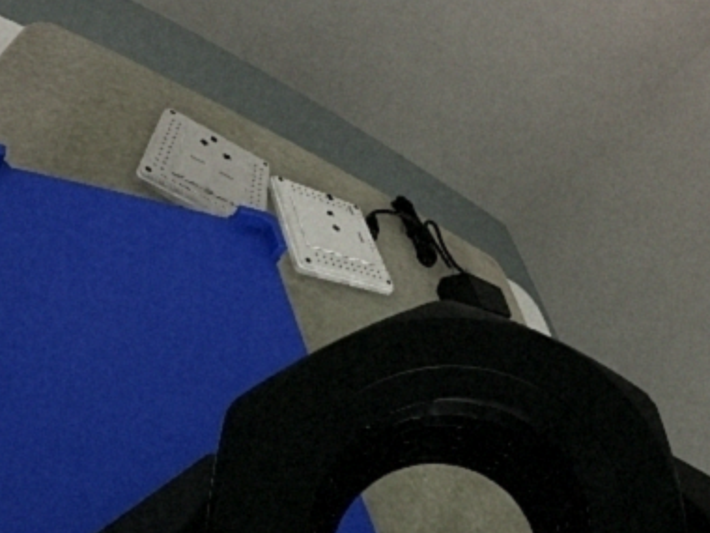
<question>With a tolerance of 0.03 metres, is the gripper pointed at the white socket panel seen at (x=346, y=244)?
A: No B: Yes</question>
<answer>A: No</answer>
<question>how far left or right do the fingers have to go to be in line with the black power adapter seen at (x=473, y=290)
A: 0.064 metres to the left B: 0.064 metres to the right</question>
<answer>B: 0.064 metres to the right</answer>
<question>In the direction the gripper is pointing, how far off is the white socket panel seen at (x=346, y=244)?
A: 1.195 metres B: 0.489 metres C: 0.313 metres D: 0.764 metres</question>
<answer>C: 0.313 metres</answer>
<question>What distance along the pointing axis separates the jaws from the black power adapter seen at (x=473, y=290)?
A: 0.341 metres B: 0.220 metres C: 0.091 metres D: 0.141 metres</question>
<answer>A: 0.341 metres</answer>
